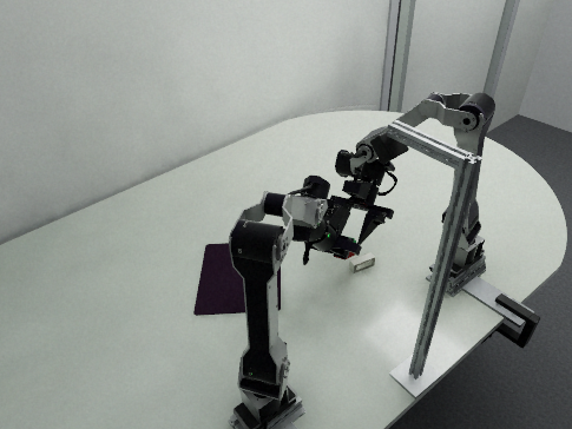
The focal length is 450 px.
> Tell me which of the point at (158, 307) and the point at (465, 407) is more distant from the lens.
point at (465, 407)
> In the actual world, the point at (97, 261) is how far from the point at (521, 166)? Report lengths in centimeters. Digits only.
134
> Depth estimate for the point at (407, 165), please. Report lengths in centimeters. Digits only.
153
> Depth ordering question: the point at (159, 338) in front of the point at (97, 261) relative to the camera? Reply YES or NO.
YES.
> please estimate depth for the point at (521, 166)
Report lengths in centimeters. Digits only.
150
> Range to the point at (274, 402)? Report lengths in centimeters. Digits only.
80
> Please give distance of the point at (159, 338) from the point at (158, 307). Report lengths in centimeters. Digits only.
10
